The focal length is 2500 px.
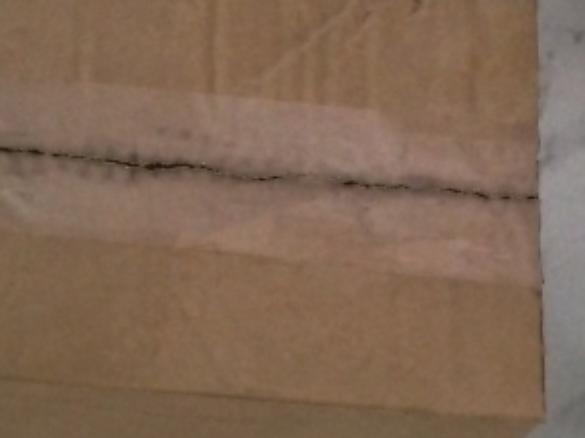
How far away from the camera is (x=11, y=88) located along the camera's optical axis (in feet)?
2.36

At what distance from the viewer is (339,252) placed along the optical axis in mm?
722

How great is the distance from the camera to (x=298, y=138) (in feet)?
2.40

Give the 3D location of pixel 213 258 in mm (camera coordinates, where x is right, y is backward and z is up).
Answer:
(-23, -714, -11)

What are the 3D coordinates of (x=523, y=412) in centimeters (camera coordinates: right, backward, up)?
(6.6, -71.5, -5.5)

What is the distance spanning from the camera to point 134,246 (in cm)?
71.1

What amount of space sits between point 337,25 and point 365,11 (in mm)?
10

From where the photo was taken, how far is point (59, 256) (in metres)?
0.70

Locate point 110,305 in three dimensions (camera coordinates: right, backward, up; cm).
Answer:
(-5.1, -70.3, -2.4)

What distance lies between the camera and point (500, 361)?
0.72m

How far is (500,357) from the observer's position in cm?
71.9

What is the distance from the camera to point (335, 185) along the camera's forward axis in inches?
28.75

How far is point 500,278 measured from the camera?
72.8cm
